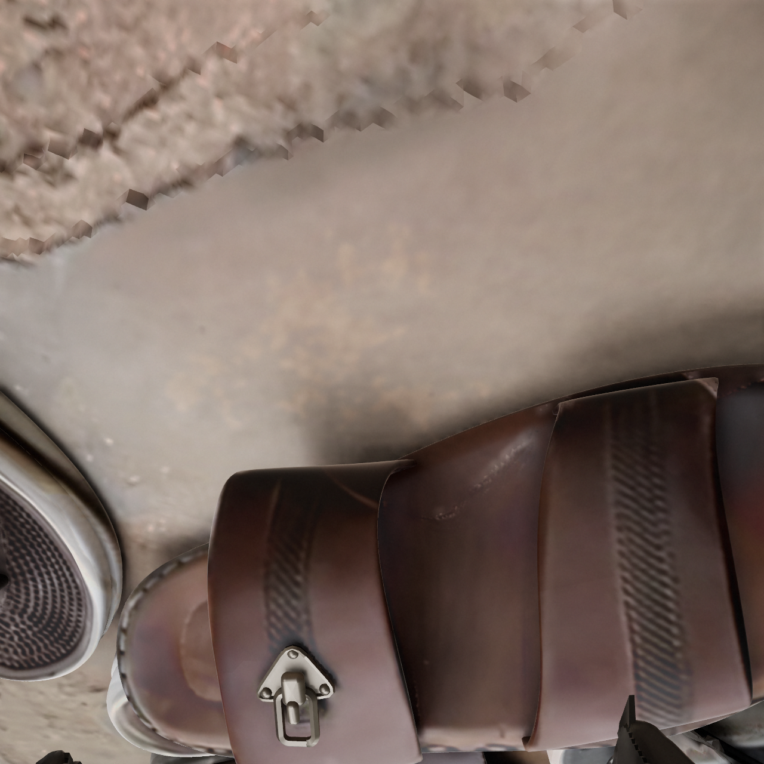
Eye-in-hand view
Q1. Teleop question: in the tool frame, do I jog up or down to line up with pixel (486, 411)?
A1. It's down.

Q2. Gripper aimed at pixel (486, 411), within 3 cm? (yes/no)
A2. no

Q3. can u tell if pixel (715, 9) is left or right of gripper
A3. My answer: right.

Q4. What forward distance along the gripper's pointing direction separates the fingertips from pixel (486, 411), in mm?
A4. 166 mm.

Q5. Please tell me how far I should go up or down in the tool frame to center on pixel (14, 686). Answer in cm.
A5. Move 22.7 cm down.

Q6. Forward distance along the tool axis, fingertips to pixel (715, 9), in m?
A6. Approx. 0.133 m.

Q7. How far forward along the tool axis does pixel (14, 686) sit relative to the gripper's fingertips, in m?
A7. Around 0.219 m to go.

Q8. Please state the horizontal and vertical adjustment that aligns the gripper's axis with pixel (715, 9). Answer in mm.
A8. Go 96 mm to the right and 109 mm up.

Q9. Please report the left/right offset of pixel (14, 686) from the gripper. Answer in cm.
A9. Approximately 20.5 cm to the left.

